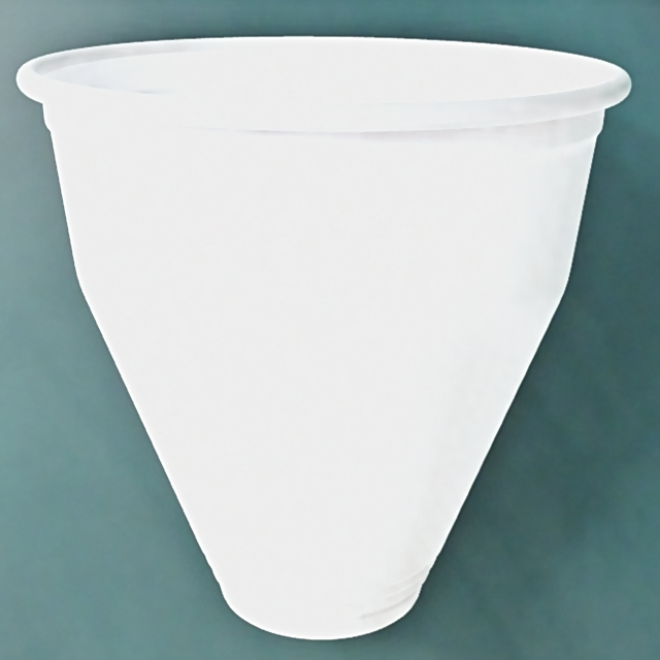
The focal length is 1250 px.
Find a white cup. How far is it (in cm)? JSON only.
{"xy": [293, 302], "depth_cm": 14.2}
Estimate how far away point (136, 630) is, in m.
0.21
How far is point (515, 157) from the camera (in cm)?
14.1
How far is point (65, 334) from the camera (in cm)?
20.8
